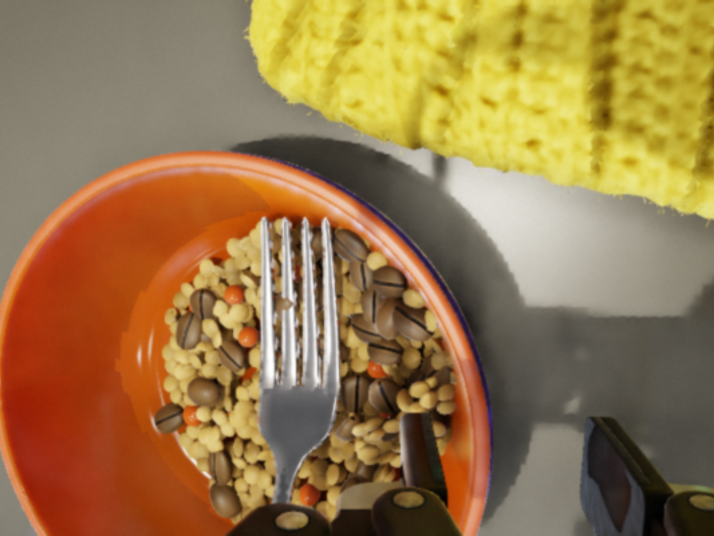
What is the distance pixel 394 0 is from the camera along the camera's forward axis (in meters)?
0.191

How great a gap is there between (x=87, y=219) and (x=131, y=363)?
0.061 m

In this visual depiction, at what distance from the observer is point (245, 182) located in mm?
201

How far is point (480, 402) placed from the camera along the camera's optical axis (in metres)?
0.175

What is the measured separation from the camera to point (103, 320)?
0.785ft

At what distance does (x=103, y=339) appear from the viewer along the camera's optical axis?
242 millimetres

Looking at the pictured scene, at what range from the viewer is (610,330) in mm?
211

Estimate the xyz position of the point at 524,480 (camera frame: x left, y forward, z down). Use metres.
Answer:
(-0.050, 0.226, 0.064)

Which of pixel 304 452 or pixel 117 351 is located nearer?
pixel 304 452

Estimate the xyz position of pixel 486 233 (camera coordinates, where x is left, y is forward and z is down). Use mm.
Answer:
(-37, 217, -10)

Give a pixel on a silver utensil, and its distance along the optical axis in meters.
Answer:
(290, 434), 0.216 meters

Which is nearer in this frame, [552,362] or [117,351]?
[552,362]

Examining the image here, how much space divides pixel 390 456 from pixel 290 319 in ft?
0.157

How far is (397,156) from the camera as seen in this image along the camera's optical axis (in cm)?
22.1

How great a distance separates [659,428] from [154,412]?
0.517ft

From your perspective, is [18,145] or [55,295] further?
[18,145]

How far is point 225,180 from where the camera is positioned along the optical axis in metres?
0.201

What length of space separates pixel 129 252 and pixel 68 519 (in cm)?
8.1
